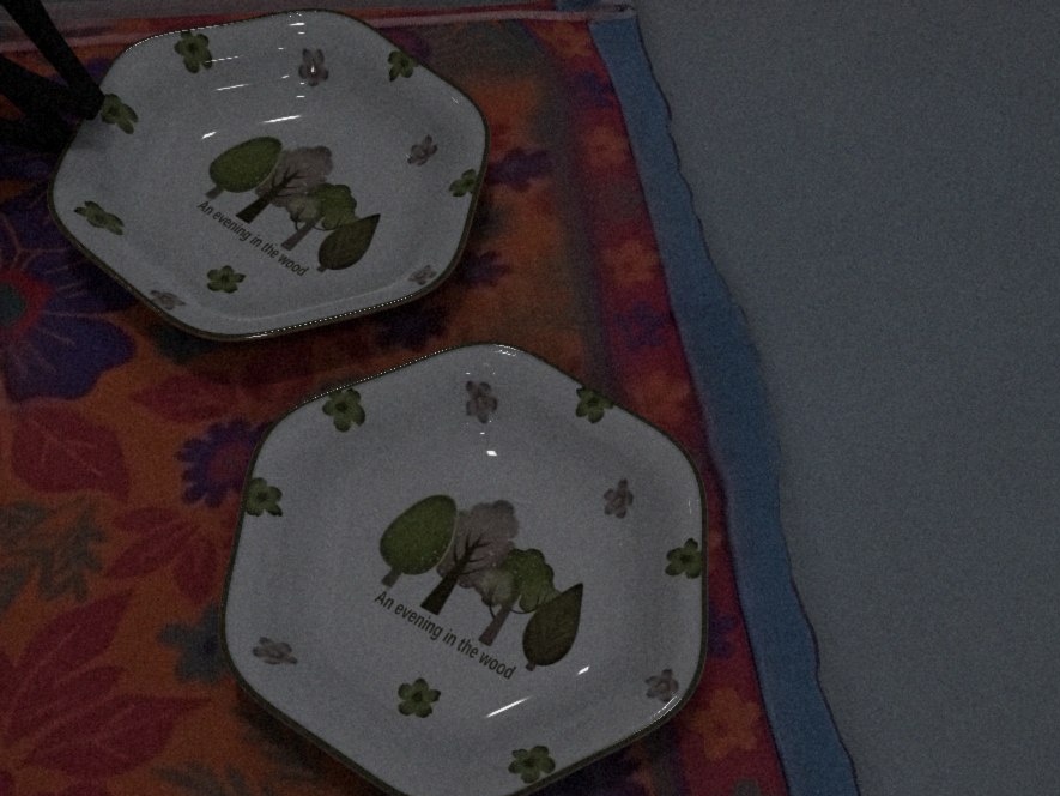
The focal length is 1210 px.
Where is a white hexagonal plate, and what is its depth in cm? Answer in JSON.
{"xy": [294, 134], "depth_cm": 61.2}
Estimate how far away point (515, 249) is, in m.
0.60
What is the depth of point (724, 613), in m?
0.52
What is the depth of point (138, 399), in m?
0.54
